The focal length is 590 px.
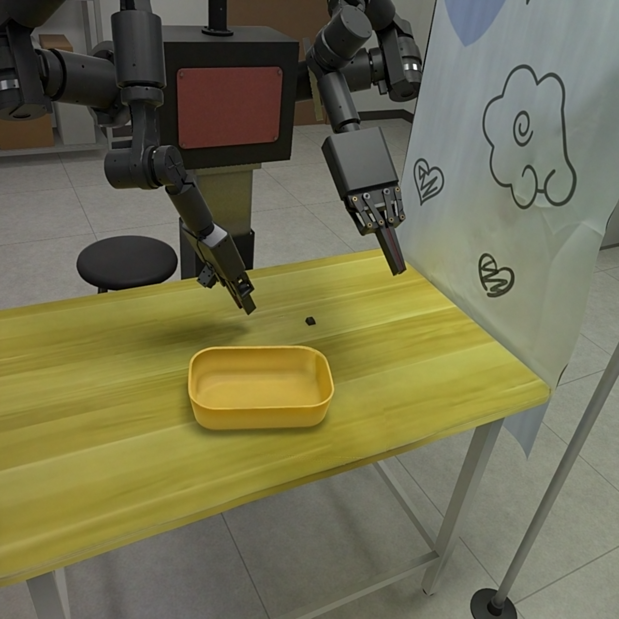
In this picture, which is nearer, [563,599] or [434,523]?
[563,599]

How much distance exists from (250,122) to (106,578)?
1191mm

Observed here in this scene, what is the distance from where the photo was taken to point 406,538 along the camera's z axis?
1.699 meters

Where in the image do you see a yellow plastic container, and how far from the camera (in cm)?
(290,383), 108.8 cm

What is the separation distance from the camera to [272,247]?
10.039 feet

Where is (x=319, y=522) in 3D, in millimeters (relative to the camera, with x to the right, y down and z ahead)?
(29, 617, 1719)

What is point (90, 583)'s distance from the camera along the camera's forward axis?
1506 mm

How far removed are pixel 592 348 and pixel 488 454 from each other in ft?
5.144

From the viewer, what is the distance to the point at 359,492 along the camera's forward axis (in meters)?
1.821

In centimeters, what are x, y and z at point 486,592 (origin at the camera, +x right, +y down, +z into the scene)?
(47.0, 75.3, 157.4)

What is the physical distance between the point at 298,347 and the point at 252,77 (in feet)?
1.972

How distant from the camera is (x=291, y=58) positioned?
4.213ft

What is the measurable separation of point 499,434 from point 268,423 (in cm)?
135.1

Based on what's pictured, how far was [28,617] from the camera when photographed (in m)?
1.423

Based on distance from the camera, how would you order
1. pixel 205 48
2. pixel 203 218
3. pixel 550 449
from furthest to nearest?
1. pixel 550 449
2. pixel 205 48
3. pixel 203 218

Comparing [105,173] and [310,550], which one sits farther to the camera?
[310,550]

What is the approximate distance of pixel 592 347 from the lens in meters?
2.580

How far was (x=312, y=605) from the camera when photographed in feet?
4.368
